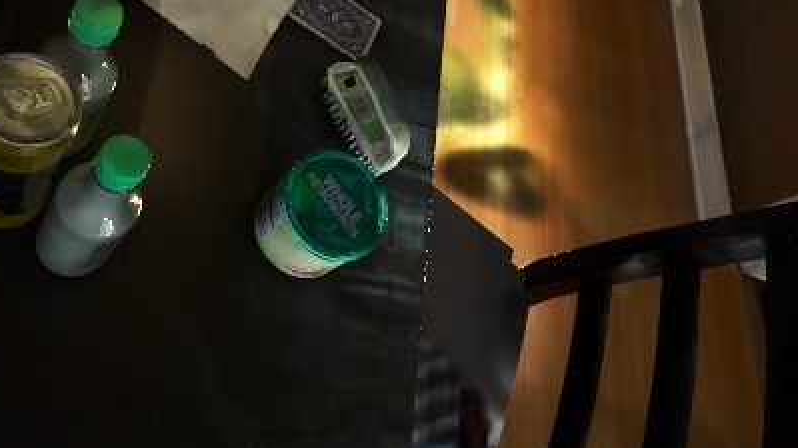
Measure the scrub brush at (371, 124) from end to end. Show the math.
Actual size: about 10.7 cm
Opposite edges: (341, 62), (393, 167)
Size in pixels = sqrt((393 - 341)^2 + (167 - 62)^2) = 117 px
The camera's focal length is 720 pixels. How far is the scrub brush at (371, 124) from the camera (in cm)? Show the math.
Distance = focal length * actual size / size in pixels = 720 * 10.7 / 117 = 65.8 cm
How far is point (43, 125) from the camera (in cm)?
37.7
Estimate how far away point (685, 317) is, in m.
0.858
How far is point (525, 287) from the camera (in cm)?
108.2
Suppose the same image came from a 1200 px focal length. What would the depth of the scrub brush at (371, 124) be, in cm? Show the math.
Distance = focal length * actual size / size in pixels = 1200 * 10.7 / 117 = 109.7 cm
